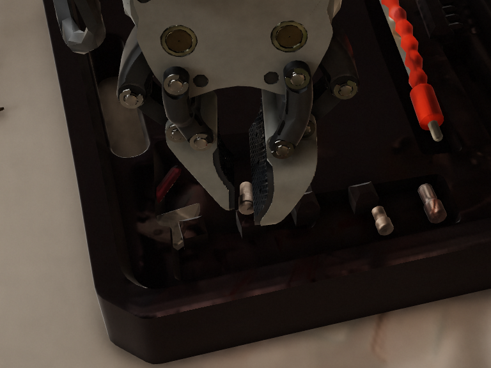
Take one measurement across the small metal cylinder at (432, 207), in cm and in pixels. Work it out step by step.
Real span ~ 2.1 cm
Edges: (422, 184), (440, 222)
Apparent span = sqrt((440 - 422)**2 + (222 - 184)**2) = 42 px
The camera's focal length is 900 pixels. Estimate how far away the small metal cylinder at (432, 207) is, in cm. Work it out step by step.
Distance from the camera = focal length * real span / apparent span = 900 * 2.1 / 42 = 45.0 cm
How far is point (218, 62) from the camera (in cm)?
32.3
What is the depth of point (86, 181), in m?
0.440
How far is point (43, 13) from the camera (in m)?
0.588
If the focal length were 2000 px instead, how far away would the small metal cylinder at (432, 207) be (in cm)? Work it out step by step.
Distance from the camera = focal length * real span / apparent span = 2000 * 2.1 / 42 = 100.0 cm
